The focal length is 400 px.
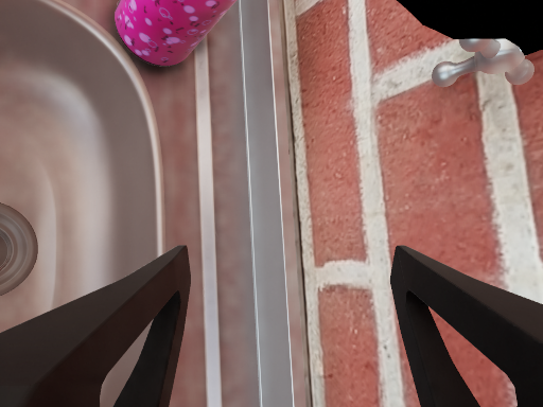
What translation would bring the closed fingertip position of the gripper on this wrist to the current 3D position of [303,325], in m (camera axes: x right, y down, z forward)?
(0.021, 0.086, 0.216)

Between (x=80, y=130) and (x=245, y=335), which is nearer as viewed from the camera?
(x=245, y=335)

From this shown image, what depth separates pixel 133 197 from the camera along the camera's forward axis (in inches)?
15.21

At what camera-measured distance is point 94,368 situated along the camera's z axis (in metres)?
0.06

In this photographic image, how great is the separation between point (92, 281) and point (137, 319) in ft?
1.18

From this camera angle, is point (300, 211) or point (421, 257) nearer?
point (421, 257)

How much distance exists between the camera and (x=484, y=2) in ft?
0.05

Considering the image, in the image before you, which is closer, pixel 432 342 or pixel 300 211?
pixel 432 342

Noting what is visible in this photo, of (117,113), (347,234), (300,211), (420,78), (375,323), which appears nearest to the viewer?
(420,78)

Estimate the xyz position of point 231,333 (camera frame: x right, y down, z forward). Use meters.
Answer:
(-0.035, 0.115, 0.357)

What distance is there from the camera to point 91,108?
40.8 centimetres

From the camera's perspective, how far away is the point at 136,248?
0.38 metres

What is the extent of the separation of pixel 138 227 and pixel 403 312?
30.5cm

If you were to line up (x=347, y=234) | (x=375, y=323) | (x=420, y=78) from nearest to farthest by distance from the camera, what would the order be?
1. (x=420, y=78)
2. (x=375, y=323)
3. (x=347, y=234)

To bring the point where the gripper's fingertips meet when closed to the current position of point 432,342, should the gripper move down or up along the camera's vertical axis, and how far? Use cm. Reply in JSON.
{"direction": "down", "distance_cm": 1.9}

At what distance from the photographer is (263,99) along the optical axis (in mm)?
374

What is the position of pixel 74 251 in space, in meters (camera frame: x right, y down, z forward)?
(-0.197, 0.048, 0.403)

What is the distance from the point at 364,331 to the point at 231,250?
13.8 centimetres

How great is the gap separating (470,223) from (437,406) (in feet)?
0.51

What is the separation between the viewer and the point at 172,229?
0.35 meters

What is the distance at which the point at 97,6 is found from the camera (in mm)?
340

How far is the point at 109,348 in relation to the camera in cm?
7.0

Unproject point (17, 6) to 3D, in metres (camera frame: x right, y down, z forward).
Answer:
(-0.204, -0.158, 0.323)

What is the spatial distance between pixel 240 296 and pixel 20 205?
0.23 m

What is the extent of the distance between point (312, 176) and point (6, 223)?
0.29 metres

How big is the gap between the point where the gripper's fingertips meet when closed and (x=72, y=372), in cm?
7.7

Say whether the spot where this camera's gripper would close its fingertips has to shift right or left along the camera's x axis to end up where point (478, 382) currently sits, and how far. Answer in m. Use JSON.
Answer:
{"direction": "right", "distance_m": 0.110}
